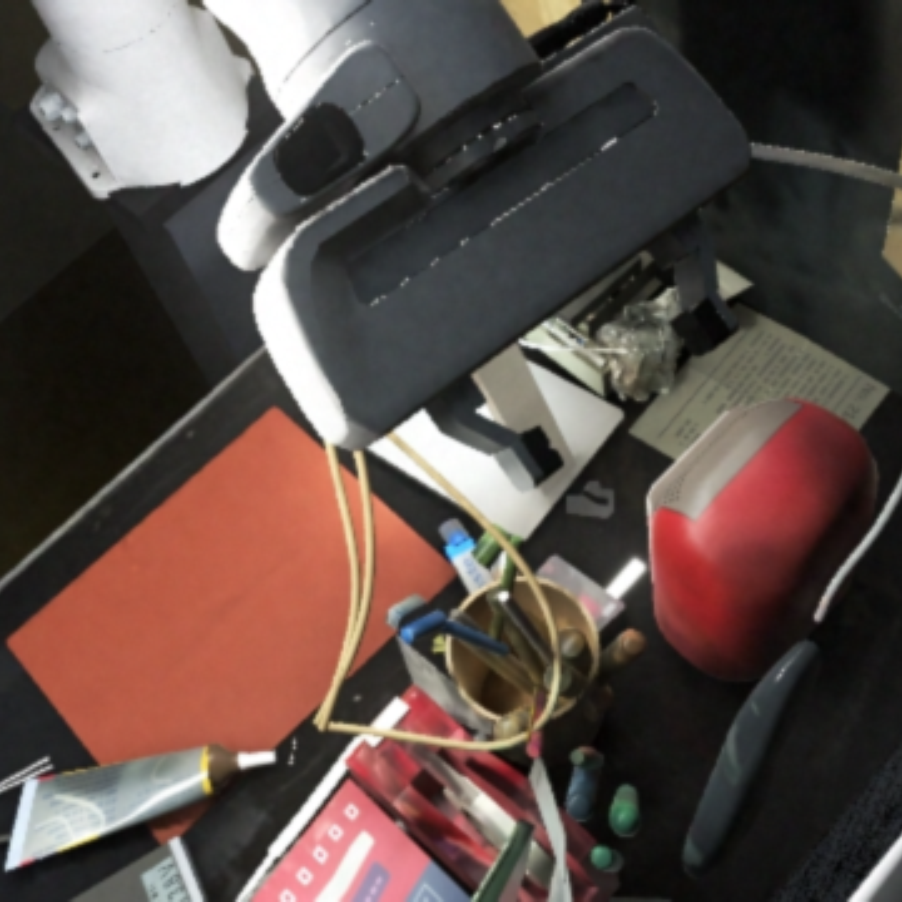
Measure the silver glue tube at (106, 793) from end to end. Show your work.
Real size: about 15.1 cm
Opposite edges: (15, 826), (227, 751)
Size in the image = sqrt((227 - 15)^2 + (826 - 751)^2) = 225 px
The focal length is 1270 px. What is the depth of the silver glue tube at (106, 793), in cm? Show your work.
Depth = focal length * real size / size in the image = 1270 * 15.1 / 225 = 85.2 cm
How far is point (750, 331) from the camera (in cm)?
93.0
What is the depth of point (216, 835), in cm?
81.5
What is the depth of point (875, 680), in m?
0.786
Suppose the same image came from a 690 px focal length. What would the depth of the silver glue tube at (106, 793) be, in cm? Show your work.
Depth = focal length * real size / size in the image = 690 * 15.1 / 225 = 46.3 cm
